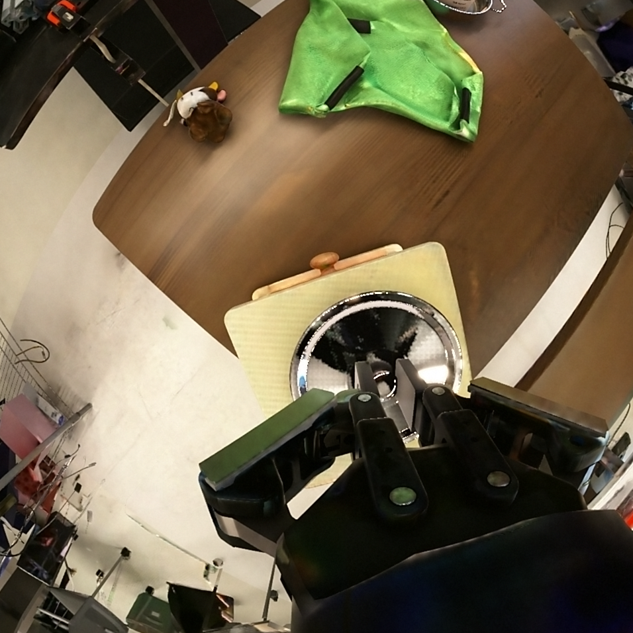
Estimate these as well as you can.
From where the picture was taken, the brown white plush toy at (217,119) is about 0.24 m away.
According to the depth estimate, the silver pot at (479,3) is 0.22 m from the camera.
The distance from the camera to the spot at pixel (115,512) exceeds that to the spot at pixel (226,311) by 0.98 m.
